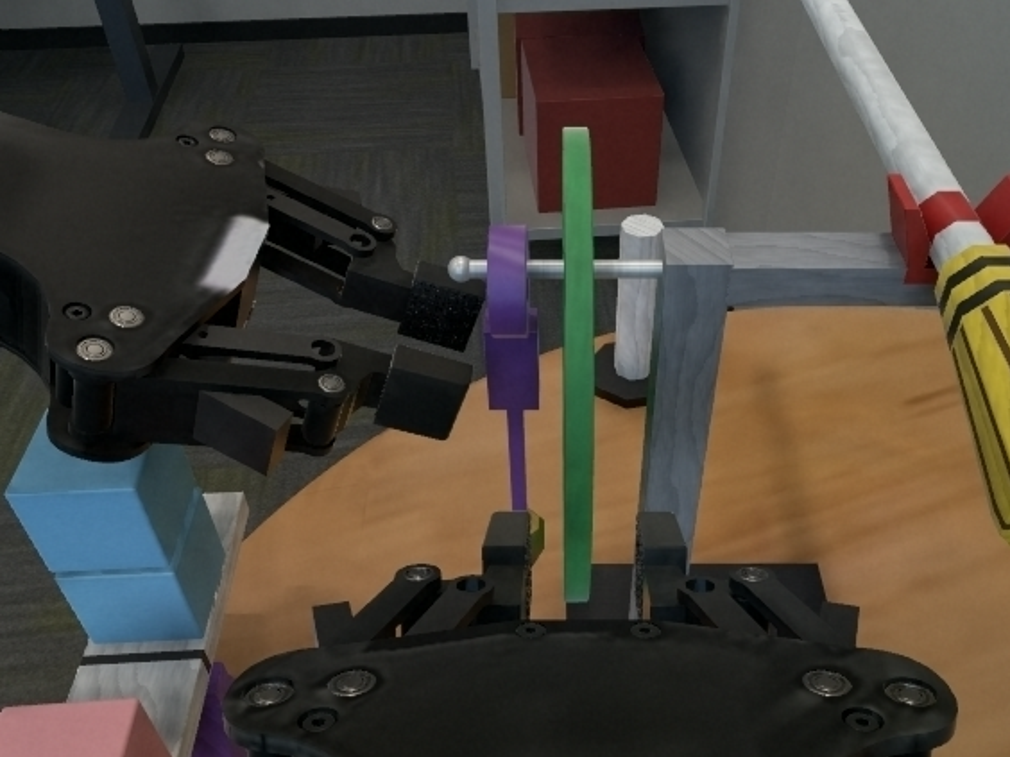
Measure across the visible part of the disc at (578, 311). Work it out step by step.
True size ≈ 10.7 cm
Endpoints: (578, 127), (578, 601)
Apparent size = 601 − 127 = 474 px
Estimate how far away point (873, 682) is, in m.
0.119
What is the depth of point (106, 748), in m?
0.203
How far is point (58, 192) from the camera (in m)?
0.191
